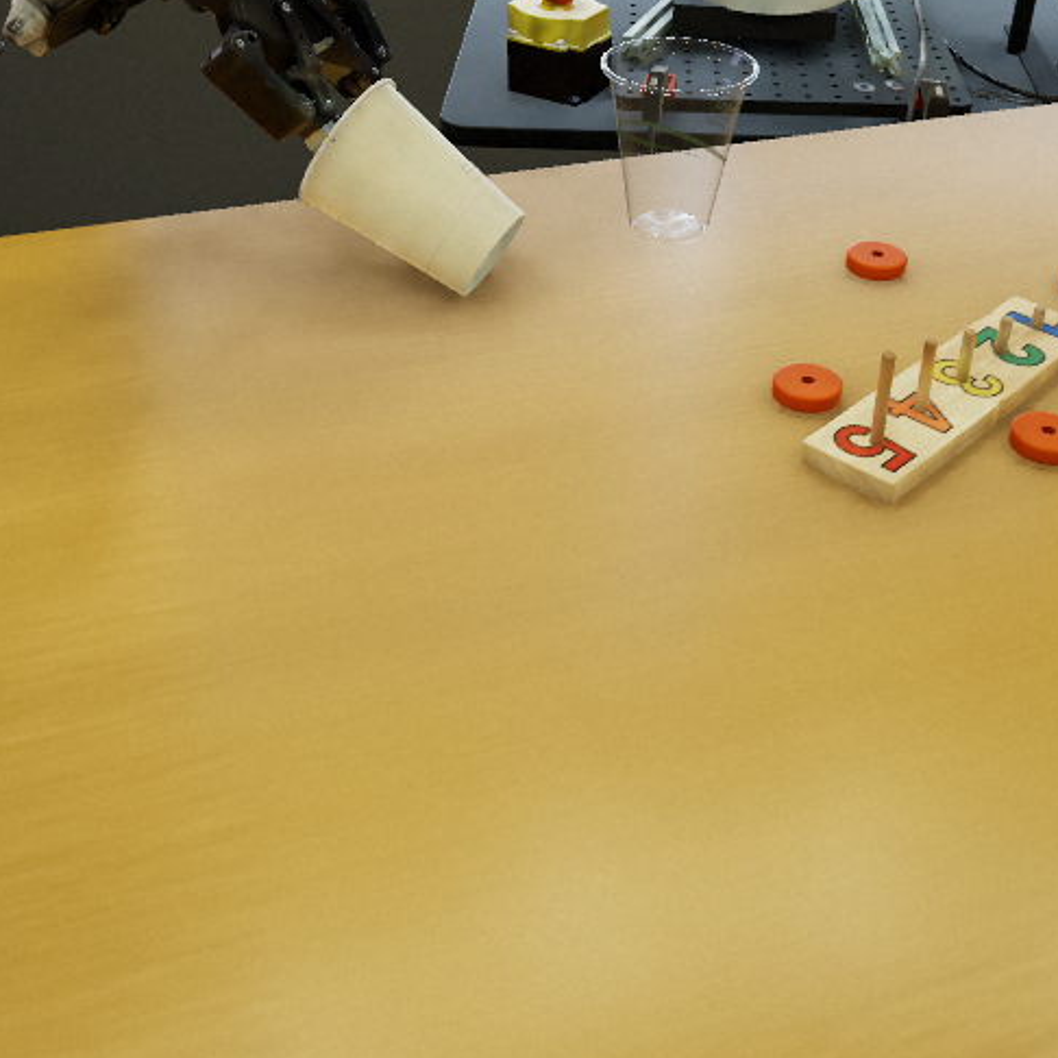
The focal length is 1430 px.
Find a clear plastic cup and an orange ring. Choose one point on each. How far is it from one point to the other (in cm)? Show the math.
Clear plastic cup: pixel (684, 75), depth ≈ 91.1 cm
Orange ring: pixel (891, 268), depth ≈ 87.2 cm
Offset in the image plane ≈ 17.8 cm
Depth offset = 91.1 - 87.2 = 3.9 cm
Distance = sqrt(offset in the image plane^2 + depth offset^2) = sqrt(17.8^2 + 3.9^2) = 18.2 cm
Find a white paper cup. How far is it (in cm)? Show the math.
Location: (436, 210)
Edges: (378, 245), (451, 144)
Size in pixels = sqrt((451 - 378)^2 + (245 - 144)^2) = 125 px
Actual size ≈ 7.2 cm
Depth = focal length * actual size / size in pixels = 1430 * 7.2 / 125 = 82.4 cm
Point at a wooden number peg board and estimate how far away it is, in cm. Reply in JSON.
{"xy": [963, 390], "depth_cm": 75.3}
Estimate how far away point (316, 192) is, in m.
0.812
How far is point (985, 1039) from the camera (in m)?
0.458
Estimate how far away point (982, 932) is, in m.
0.491
